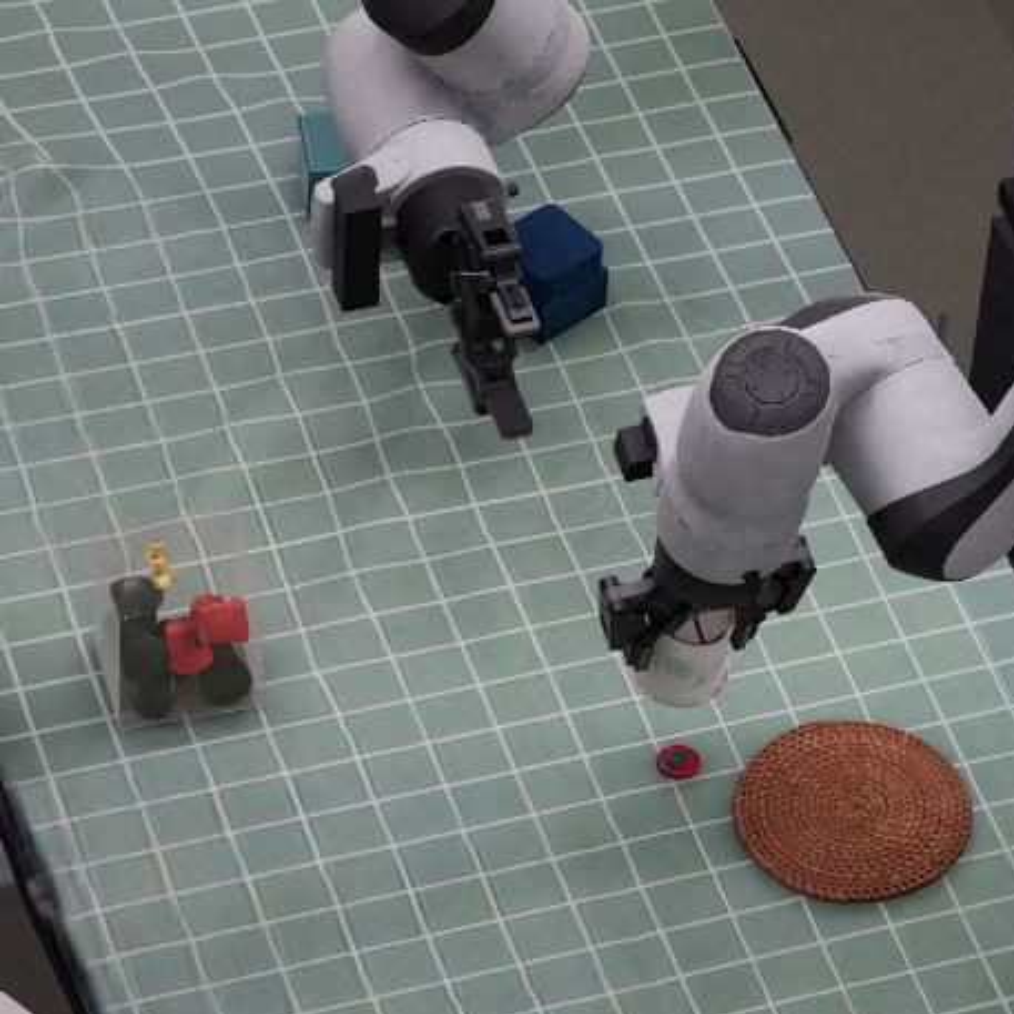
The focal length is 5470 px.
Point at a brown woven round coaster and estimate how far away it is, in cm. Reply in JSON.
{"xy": [848, 810], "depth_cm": 353.3}
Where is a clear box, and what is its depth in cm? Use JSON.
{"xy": [185, 662], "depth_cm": 351.6}
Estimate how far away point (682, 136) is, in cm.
397.2
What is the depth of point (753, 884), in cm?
349.5
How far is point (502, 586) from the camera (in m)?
3.655
